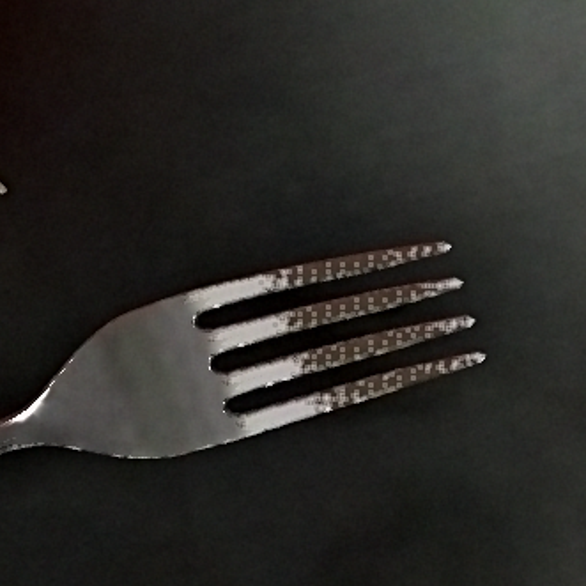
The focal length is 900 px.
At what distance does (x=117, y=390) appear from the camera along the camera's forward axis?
0.145 m

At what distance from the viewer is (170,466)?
0.487 ft

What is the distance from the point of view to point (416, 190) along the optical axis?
0.137m

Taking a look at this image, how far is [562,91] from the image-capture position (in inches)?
5.18

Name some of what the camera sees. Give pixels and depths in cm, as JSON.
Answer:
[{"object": "silver utensil", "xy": [156, 376], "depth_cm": 14.5}]

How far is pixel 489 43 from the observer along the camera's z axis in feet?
0.436

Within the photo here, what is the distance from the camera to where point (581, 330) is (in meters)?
0.135

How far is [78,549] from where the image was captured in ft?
0.501

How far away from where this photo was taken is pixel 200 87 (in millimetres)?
141

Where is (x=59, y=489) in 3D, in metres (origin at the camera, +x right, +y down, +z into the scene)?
(-0.037, 0.032, 0.152)
